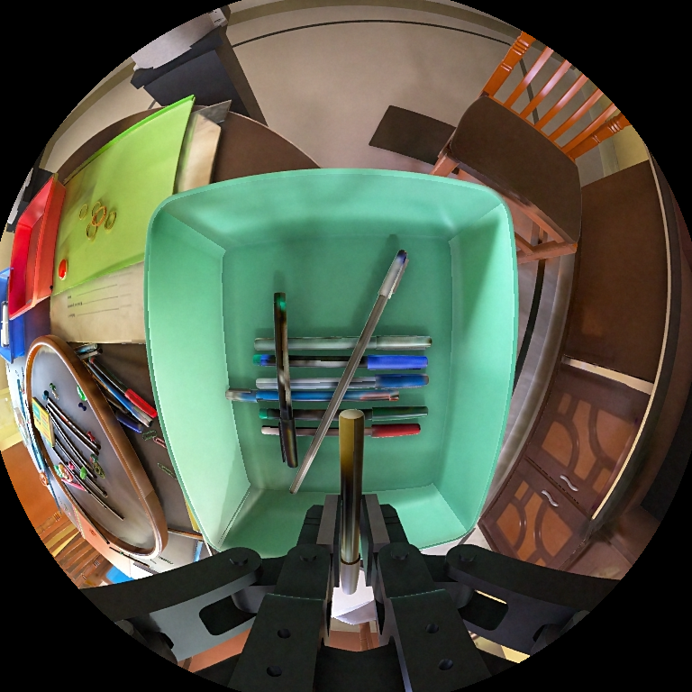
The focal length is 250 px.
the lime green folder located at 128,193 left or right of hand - left
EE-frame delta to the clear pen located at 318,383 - 2.4 centimetres to the left; 5.2 centimetres up; 10.3 centimetres forward
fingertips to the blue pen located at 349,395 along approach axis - 10.5 centimetres
